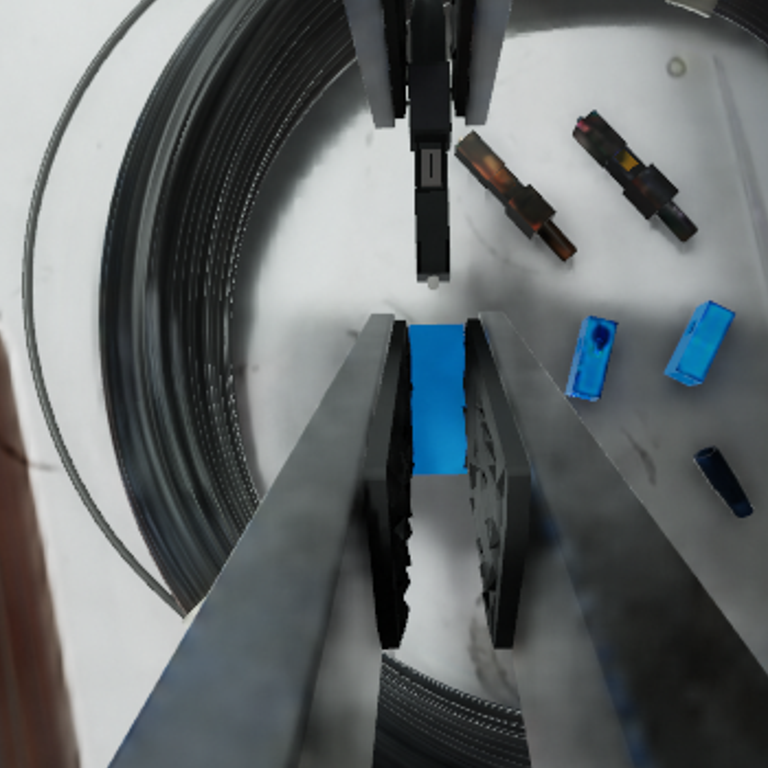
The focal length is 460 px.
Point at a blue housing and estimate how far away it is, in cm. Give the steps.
Position in the image: (701, 332)
Opposite edges: (681, 381), (719, 305)
Size in the image = sqrt((719 - 681)^2 + (381 - 305)^2) = 85 px
Physical size: about 2.7 cm
Distance from the camera = focal length * physical size / size in the image = 460 * 2.7 / 85 = 14.6 cm
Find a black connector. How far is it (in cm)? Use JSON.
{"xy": [431, 110], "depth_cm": 8.3}
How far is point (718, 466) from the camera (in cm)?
14.6
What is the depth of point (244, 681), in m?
0.022
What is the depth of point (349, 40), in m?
0.149
